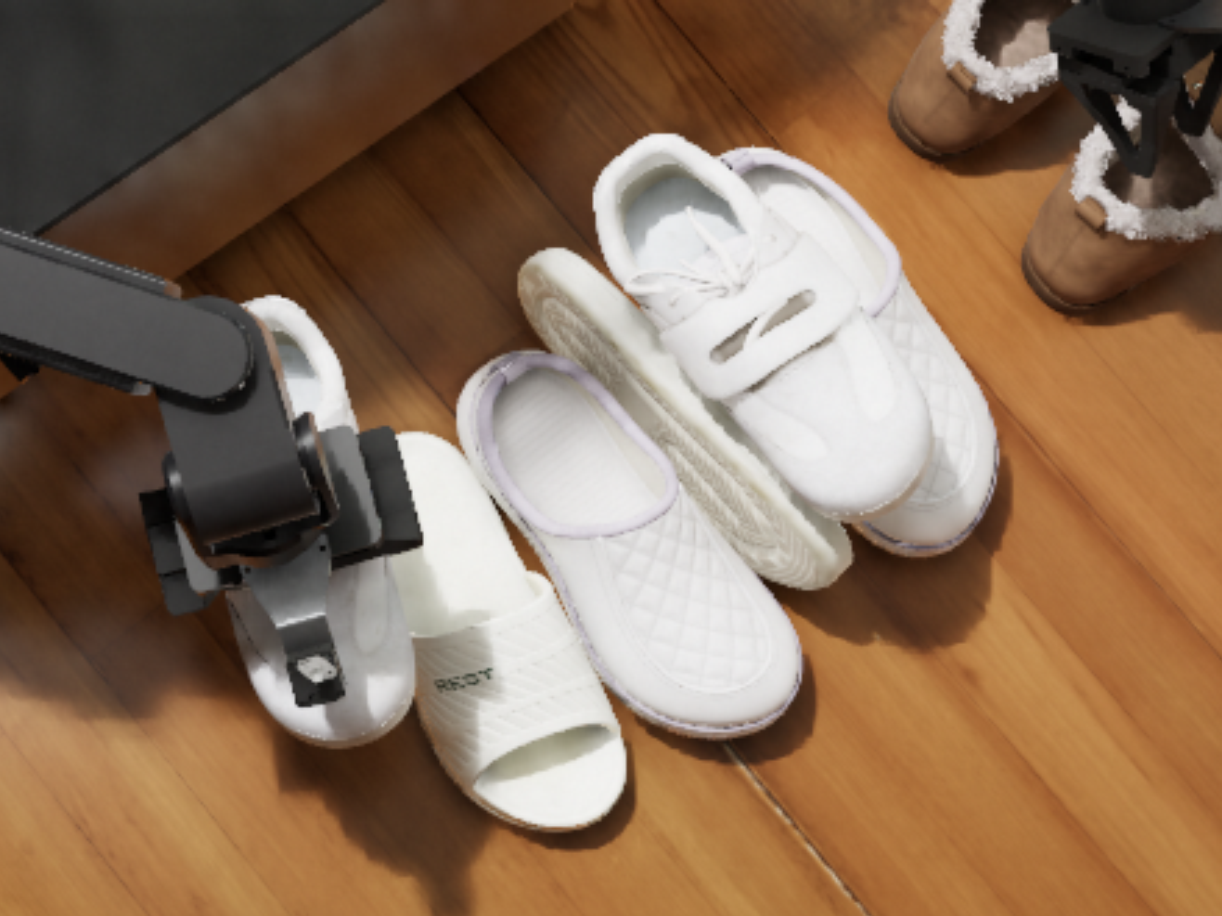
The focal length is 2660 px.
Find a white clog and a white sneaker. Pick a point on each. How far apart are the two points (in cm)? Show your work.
White clog: pixel (546, 432), depth ≈ 158.0 cm
White sneaker: pixel (666, 226), depth ≈ 154.7 cm
Gap across the image ≈ 13.5 cm
Depth gap = 158.0 - 154.7 = 3.3 cm
Total distance = √(gap across the image² + depth gap²) = √(13.5² + 3.3²) = 13.9 cm
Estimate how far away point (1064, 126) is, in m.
1.654
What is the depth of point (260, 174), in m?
1.532
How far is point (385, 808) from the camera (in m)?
1.588
